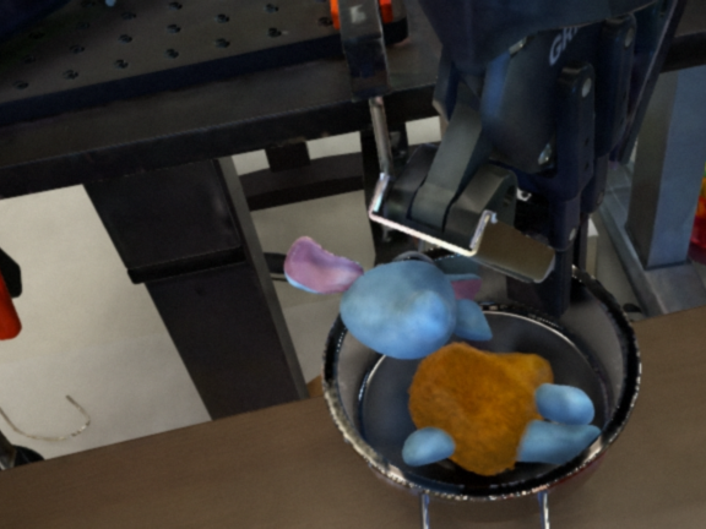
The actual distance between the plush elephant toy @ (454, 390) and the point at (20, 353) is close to 49.7 inches.
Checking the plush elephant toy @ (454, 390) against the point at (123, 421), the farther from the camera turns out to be the point at (123, 421).
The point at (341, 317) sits 10.6 inches from the camera.
